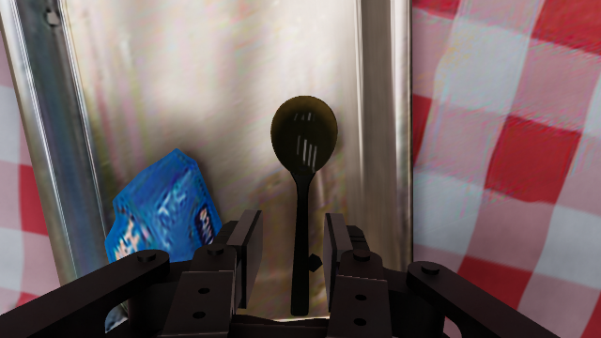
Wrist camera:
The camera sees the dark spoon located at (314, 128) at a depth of 21.1 cm.
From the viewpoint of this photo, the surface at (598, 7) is 20.2 cm away.
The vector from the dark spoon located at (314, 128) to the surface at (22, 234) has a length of 18.1 cm.
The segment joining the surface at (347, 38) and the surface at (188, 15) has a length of 8.2 cm.
